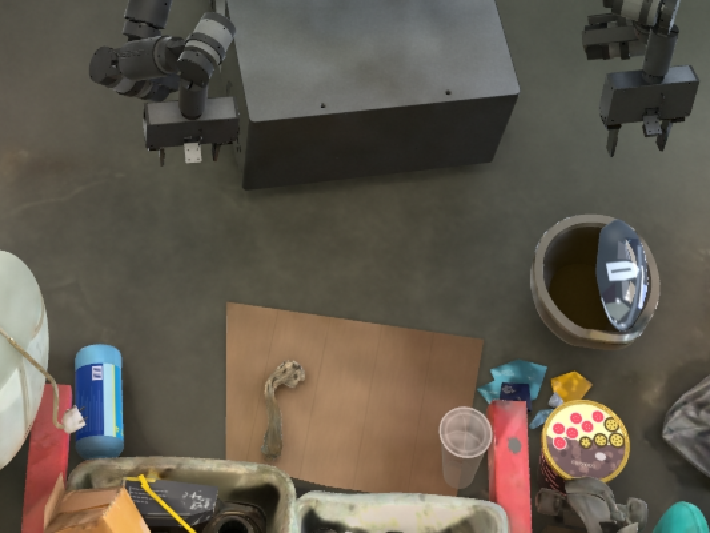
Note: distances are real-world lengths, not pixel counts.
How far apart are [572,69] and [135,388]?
1231 millimetres

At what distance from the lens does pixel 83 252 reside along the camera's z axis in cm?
297.4

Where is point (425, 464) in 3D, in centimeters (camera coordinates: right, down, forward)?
(13.7, 38.5, 285.8)

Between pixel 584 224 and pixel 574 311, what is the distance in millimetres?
193

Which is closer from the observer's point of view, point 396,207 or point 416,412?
point 416,412

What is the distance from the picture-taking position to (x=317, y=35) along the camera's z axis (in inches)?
113.77

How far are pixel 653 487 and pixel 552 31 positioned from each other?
1.084 meters

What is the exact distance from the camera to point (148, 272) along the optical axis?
2.971 m

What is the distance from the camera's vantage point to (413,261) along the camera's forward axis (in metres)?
3.054

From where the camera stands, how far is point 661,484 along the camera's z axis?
9.522 feet

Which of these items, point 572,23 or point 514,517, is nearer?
point 514,517

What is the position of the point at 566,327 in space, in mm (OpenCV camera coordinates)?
(403, 115, 2795)

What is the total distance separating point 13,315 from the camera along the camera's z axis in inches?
94.42

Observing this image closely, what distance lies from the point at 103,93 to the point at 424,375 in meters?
0.918

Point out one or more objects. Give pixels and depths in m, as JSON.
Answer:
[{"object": "clear plastic container", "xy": [456, 435], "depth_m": 2.718}]

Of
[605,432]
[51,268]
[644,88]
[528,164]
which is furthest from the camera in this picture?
[528,164]

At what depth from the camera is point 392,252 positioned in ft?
10.032

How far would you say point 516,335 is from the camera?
9.869 feet
